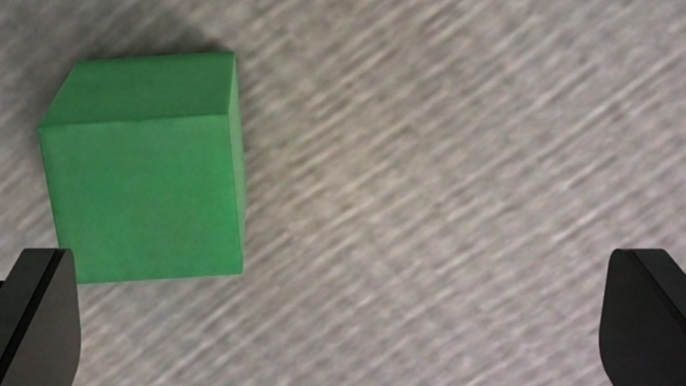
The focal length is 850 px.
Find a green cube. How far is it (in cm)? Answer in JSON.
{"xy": [122, 215], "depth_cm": 23.2}
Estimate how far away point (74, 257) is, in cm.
23.7
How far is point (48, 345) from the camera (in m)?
0.120
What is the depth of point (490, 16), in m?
0.267
